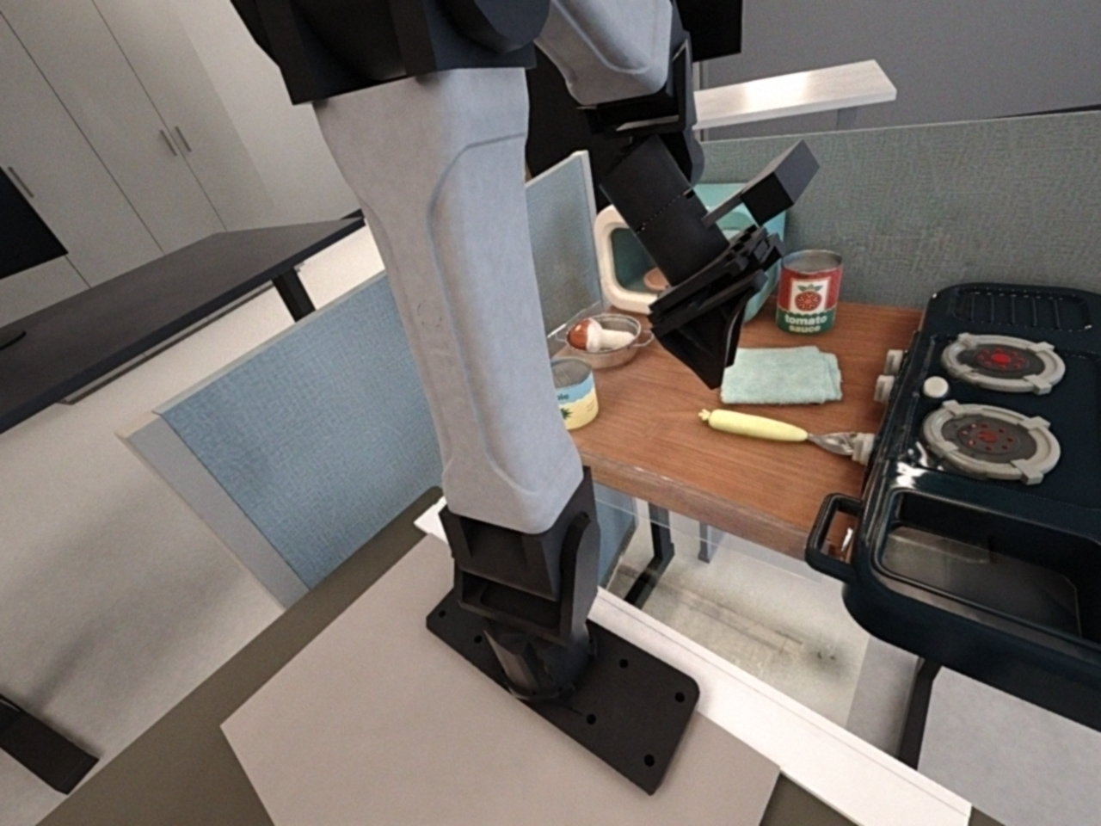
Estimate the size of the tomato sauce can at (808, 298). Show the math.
Actual span ≈ 10.4 cm
Edge pixels: (806, 335), (812, 250)
Span in pixels = √((812 - 806)² + (335 - 250)²) = 85 px
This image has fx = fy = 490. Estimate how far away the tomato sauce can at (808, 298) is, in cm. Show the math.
Distance from the camera = focal length · actual span / span in pixels = 490 · 10.4 / 85 = 60.0 cm
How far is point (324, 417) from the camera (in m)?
0.456
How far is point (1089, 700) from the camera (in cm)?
25.5
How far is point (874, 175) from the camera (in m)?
0.558
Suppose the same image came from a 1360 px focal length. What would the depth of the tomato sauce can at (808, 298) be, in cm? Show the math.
Distance from the camera = focal length · actual span / span in pixels = 1360 · 10.4 / 85 = 166.4 cm
